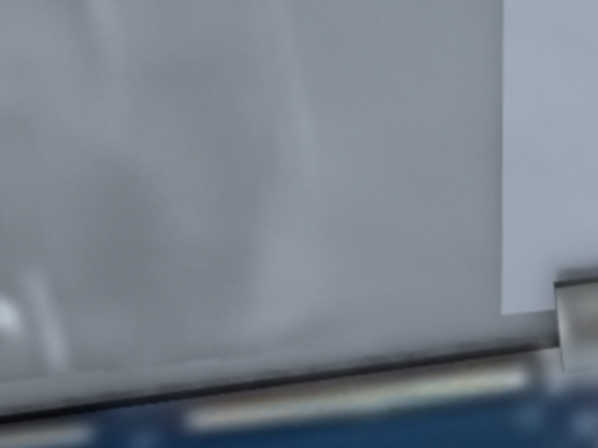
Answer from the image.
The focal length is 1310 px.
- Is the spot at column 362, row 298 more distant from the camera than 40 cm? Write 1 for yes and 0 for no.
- 0
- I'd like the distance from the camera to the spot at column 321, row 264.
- I'd say 17.6 cm.
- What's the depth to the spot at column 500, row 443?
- Depth: 18.2 cm.
